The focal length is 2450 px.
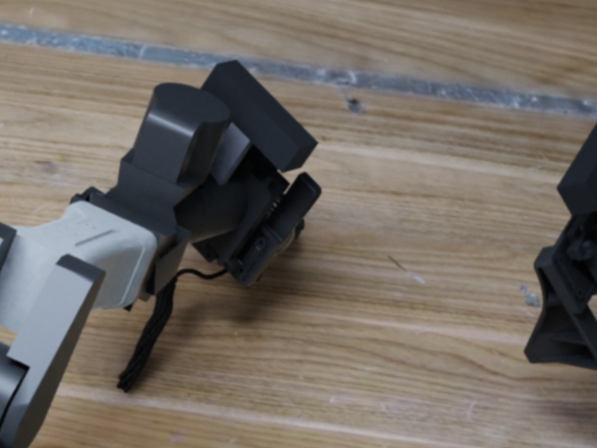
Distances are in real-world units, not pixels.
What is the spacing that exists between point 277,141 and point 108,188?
0.875 ft

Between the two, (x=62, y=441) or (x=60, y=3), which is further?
(x=60, y=3)

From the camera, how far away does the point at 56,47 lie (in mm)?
2069

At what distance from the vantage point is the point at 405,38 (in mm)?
2145

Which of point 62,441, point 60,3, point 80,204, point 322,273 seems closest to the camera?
point 80,204

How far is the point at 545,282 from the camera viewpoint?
1.77m

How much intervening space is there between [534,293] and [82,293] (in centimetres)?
62.1

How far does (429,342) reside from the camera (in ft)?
6.37

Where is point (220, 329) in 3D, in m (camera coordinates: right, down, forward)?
(-0.061, 0.082, 1.915)

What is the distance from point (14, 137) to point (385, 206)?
0.31 meters

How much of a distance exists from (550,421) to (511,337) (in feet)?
0.27

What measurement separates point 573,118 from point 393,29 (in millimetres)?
177

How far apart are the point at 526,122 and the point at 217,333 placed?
0.37 m

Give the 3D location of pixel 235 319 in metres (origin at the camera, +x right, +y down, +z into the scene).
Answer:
(-0.049, 0.075, 1.924)

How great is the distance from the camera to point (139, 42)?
2.09m

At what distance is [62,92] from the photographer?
6.691 ft

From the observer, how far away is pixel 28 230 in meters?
1.51

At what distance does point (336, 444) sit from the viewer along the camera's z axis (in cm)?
186.6

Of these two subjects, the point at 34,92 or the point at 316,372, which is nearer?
the point at 316,372

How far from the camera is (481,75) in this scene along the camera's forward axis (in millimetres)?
2133

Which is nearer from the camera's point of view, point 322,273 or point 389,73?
point 322,273

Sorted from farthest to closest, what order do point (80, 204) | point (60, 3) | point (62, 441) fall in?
point (60, 3), point (62, 441), point (80, 204)

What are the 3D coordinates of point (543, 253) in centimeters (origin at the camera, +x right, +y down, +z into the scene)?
(17.6, 2.1, 176.0)
